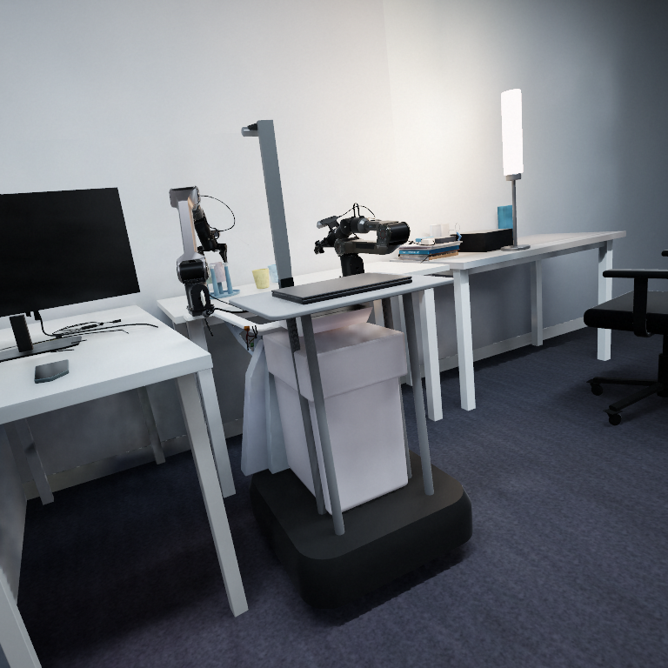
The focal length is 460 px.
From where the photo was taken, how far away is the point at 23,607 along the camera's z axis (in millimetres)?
1383

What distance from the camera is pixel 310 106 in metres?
2.282

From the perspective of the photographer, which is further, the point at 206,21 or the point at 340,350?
the point at 206,21

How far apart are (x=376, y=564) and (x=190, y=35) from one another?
2175 mm

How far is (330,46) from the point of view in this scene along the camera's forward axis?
228.0cm

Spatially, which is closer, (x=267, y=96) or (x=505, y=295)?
(x=267, y=96)

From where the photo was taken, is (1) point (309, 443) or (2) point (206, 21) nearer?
(1) point (309, 443)

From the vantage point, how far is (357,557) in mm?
1172

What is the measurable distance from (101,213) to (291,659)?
51.48 inches

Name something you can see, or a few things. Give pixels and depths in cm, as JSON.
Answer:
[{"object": "laptop", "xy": [386, 280], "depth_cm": 120.3}, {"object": "blue cup stand", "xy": [231, 291], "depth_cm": 197.4}]

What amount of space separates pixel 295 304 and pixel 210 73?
150.5 cm

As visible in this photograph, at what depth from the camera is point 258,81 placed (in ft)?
7.070

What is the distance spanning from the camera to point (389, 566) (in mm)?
1215

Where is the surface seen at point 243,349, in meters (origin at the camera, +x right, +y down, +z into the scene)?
(-0.458, 0.077, 2.329)

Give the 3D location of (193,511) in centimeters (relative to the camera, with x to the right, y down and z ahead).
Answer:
(-53.6, 67.5, 176.4)

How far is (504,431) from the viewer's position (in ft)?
6.777

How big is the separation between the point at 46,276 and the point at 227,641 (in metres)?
1.103

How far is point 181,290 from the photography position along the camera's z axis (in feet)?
7.058
